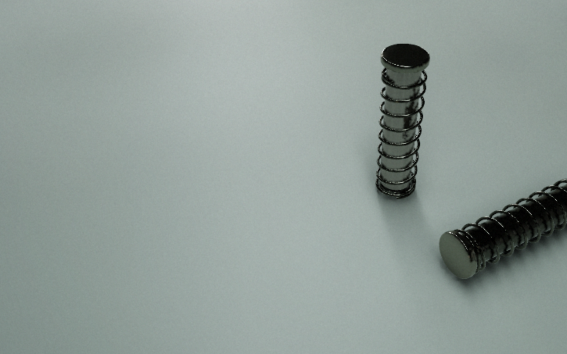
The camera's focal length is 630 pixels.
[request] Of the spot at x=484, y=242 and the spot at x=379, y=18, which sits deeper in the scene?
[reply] The spot at x=379, y=18
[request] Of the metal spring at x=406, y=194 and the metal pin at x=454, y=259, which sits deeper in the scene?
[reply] The metal spring
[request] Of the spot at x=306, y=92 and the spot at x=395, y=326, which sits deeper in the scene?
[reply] The spot at x=306, y=92
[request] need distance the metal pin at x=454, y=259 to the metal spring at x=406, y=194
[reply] 0.040 m
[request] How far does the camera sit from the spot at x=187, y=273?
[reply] 0.216 m
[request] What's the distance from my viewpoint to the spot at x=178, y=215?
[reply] 0.238 m
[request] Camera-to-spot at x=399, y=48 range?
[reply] 0.207 m
